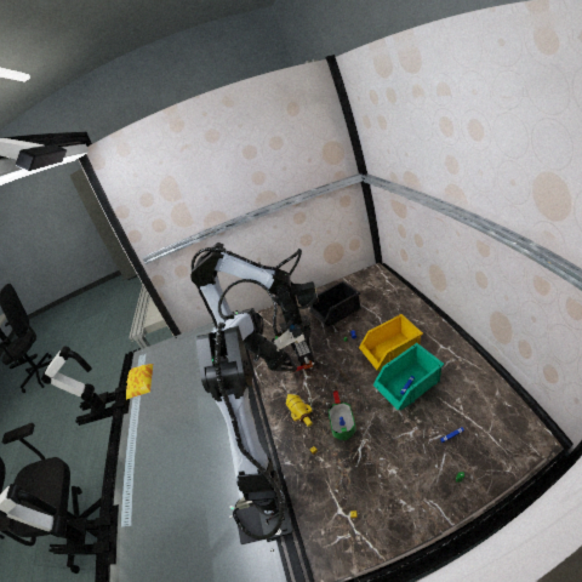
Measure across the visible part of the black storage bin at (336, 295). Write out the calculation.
Actual size ≈ 19.2 cm
Edge pixels: (315, 315), (358, 291)
Size in the image = √((358 - 315)² + (315 - 291)²) = 49 px
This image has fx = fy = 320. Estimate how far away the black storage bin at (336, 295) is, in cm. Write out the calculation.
Distance from the camera = focal length × actual size / size in the image = 320 × 19.2 / 49 = 125.4 cm
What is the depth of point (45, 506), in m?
0.572
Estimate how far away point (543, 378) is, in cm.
56.9
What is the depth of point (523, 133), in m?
0.419
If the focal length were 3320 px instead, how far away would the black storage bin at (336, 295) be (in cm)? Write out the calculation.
Distance from the camera = focal length × actual size / size in the image = 3320 × 19.2 / 49 = 1300.9 cm
